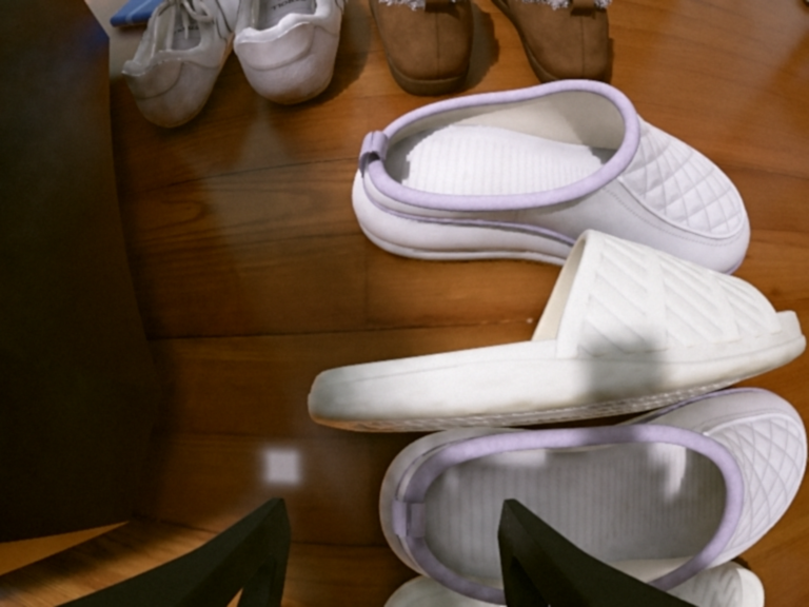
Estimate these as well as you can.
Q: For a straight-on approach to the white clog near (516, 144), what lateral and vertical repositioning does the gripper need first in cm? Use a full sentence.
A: For the TCP to aim directly at the white clog near (516, 144), the required in-plane correction is 7.3 centimetres right and 11.0 centimetres up.
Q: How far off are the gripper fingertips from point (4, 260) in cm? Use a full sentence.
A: Point (4, 260) is located 18.6 centimetres from the end effector's fingertips.
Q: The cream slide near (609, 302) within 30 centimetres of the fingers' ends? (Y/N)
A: Y
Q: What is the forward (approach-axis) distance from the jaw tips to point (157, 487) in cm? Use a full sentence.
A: Ignoring sideways offset, point (157, 487) is ahead of the fingertips along the approach axis by 10.8 centimetres.
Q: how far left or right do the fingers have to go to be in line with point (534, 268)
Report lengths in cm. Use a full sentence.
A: The off-center distance of point (534, 268) from the gripper centerline is 8.8 centimetres right.
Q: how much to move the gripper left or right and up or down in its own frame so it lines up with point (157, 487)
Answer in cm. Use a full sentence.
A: Aligning the claw with point (157, 487) in gripper coordinates takes 16.7 centimetres left and 10.4 centimetres down.
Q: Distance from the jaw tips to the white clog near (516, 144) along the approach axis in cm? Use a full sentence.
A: In the gripper's forward direction, the gap from the tips to the white clog near (516, 144) measures 17.7 centimetres.
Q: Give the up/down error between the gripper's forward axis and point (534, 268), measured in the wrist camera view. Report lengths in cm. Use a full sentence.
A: Seen from the wrist camera, point (534, 268) sits off the gripper axis vertically, at 3.1 centimetres up.
